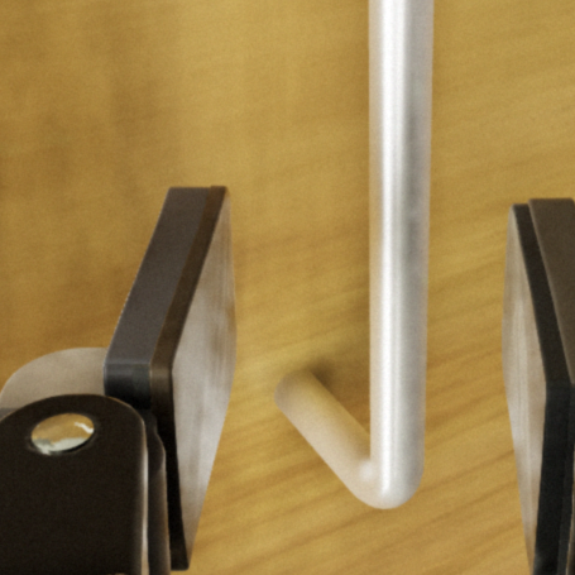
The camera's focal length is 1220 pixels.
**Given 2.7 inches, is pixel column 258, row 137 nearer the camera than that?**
Nope

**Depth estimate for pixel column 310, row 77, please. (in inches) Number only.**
6.7

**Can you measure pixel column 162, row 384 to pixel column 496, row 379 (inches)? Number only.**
5.0

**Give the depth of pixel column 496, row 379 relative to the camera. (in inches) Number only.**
8.6

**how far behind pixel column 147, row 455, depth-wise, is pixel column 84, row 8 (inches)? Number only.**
2.1

